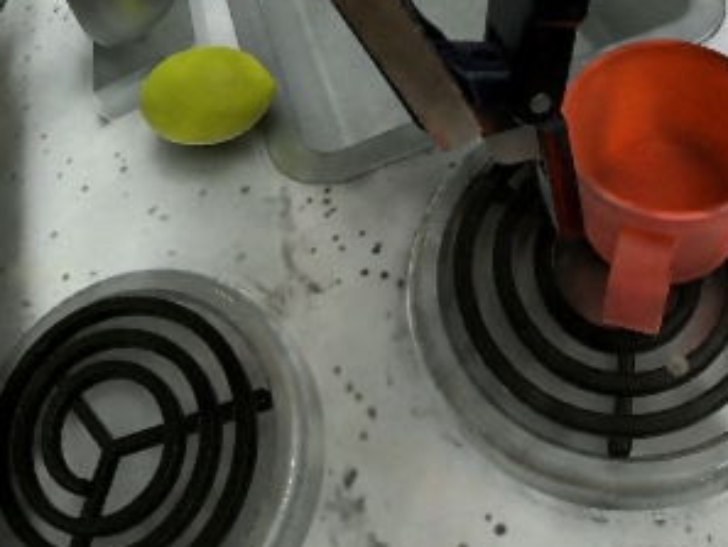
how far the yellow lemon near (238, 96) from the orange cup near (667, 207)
roughly 149 mm
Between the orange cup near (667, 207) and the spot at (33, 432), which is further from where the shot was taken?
the spot at (33, 432)
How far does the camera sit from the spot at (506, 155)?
roughly 171 mm
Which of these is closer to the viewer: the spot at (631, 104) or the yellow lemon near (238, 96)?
the spot at (631, 104)
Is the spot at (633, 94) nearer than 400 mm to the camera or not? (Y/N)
Y
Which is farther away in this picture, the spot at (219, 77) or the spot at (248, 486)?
the spot at (219, 77)
